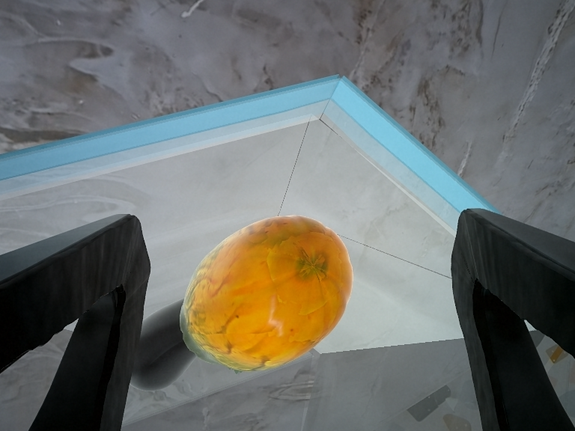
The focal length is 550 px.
Give the range difference of the orange yellow pumpkin at x=271, y=299 relative to the point at x=524, y=300. Tell me briefly.
7.3 centimetres, approximately.
Next, the distance between the orange yellow pumpkin at x=271, y=299 and the point at x=424, y=23. Tell me briefly.
Roughly 24.6 centimetres.
Tell me the distance from the viewpoint to the point at x=394, y=2. Tell me briefly.
Maybe 31.1 centimetres.
Is the point at x=526, y=138 less than 100 centimetres from the camera?
yes
I'm wondering how far the point at x=304, y=4 is from the point at x=394, y=2. Tell me briefly.
That's roughly 5.6 centimetres.
From the camera's point of view, which is nearer: the point at x=304, y=4 or the point at x=513, y=287? Tell me briefly.
The closer one is the point at x=513, y=287.
